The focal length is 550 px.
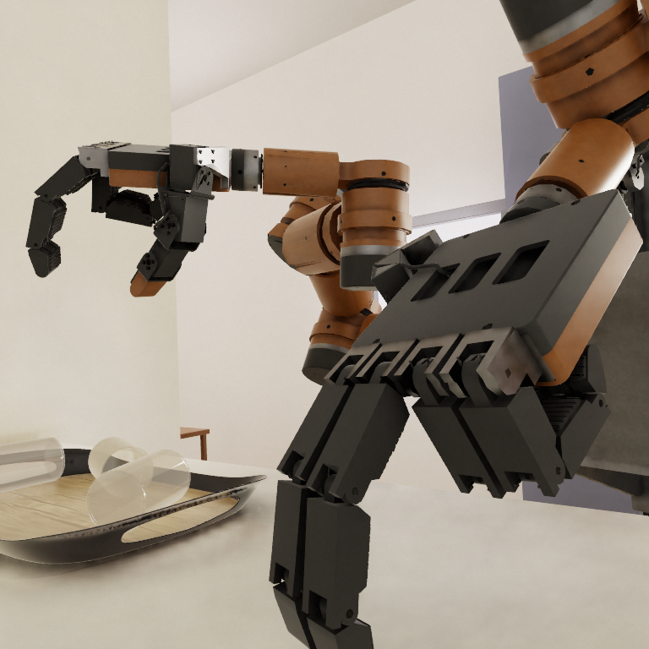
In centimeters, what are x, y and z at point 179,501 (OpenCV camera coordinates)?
(-17.9, 21.9, 68.0)

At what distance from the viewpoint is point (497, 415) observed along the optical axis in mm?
229

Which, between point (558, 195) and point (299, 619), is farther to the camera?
point (558, 195)

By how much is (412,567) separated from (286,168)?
16.17 inches

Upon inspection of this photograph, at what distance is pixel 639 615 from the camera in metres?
0.362

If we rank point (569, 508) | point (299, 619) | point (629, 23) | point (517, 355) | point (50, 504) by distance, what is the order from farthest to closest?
point (50, 504), point (569, 508), point (629, 23), point (299, 619), point (517, 355)

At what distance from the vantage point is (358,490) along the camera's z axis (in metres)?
0.250

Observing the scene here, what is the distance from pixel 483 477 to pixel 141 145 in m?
0.542

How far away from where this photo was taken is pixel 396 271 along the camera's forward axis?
0.371 m

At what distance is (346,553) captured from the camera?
24.3cm

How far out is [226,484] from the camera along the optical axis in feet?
2.352

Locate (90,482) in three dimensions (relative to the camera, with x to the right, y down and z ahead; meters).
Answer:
(-0.339, 0.230, 0.798)

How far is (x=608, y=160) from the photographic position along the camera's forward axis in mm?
360

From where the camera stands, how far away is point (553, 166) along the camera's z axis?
35.3cm

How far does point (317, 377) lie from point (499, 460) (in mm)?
860

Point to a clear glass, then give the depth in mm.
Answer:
(31,466), 766 mm

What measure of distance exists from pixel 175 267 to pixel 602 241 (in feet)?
1.335

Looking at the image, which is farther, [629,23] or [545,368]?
[629,23]
